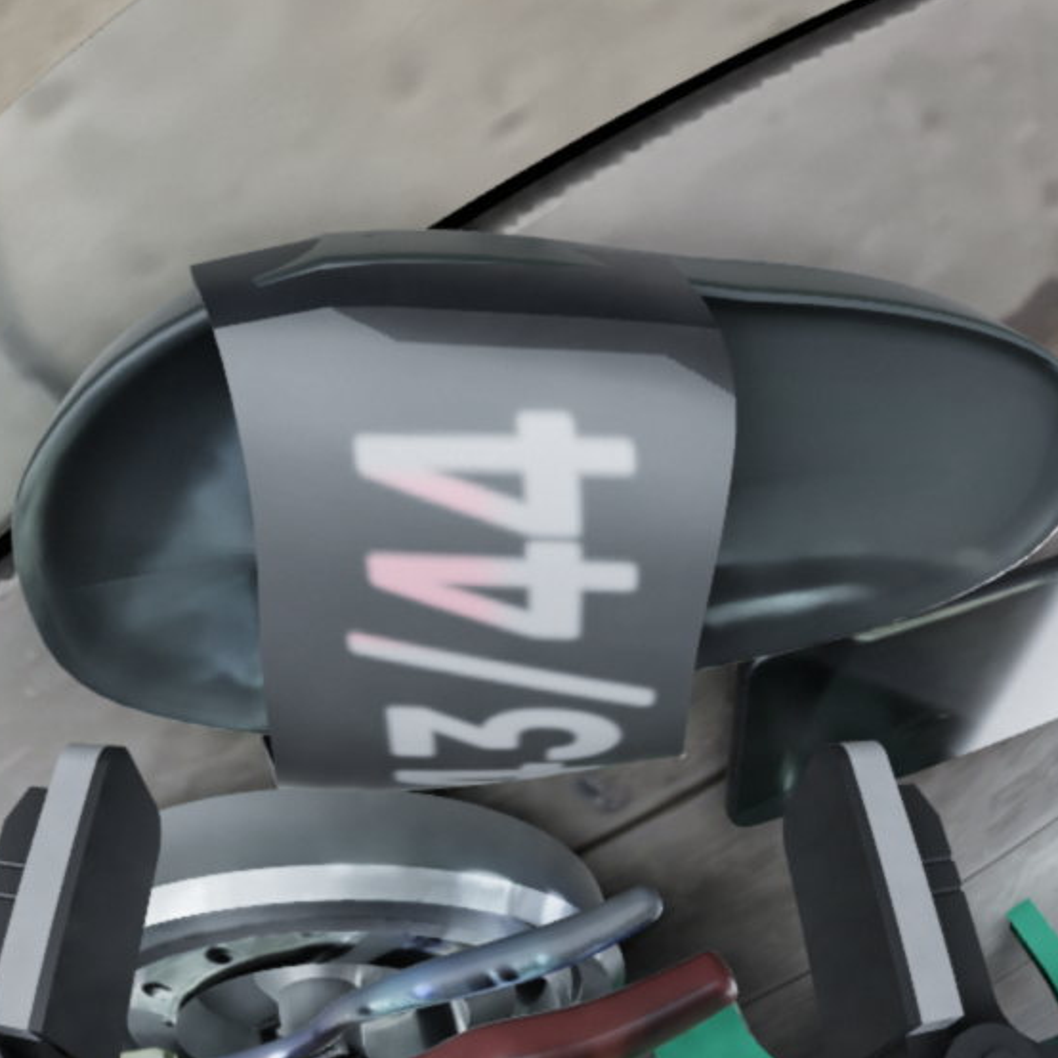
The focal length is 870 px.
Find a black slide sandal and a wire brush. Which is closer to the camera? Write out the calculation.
Black slide sandal: pixel (390, 581), depth ≈ 11.8 cm
Wire brush: pixel (587, 1049), depth ≈ 22.0 cm
Compare the depths: 11.8 < 22.0
Answer: black slide sandal
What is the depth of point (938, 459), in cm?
16.4
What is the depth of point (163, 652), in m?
0.155
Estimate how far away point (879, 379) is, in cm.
15.1
